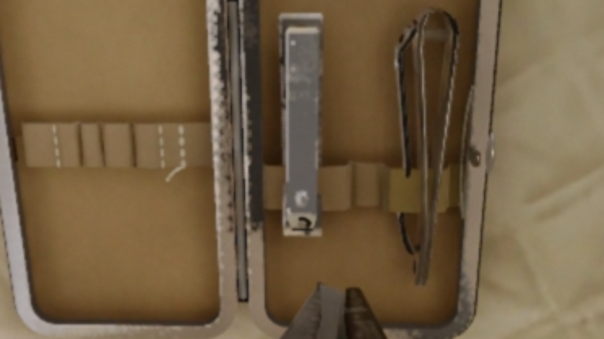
Question: If I'm looking through this camera, how far away is the small silver nail clipper at 296,193?
Answer: 17.5 cm.

Question: Quick one: depth of pixel 307,38?
Answer: 16.8 cm.

Question: Now find how far pixel 372,188 is from the small silver nail clipper at 296,193.
Answer: 2.0 cm.

Question: Find the depth of pixel 416,201.
Answer: 17.7 cm.

Question: the depth at pixel 130,17?
Answer: 17.2 cm.

Question: What depth would a depth sensor at the camera report for pixel 0,7?
Answer: 17.2 cm.

Question: Give me the depth of pixel 372,188.
Answer: 18.1 cm.

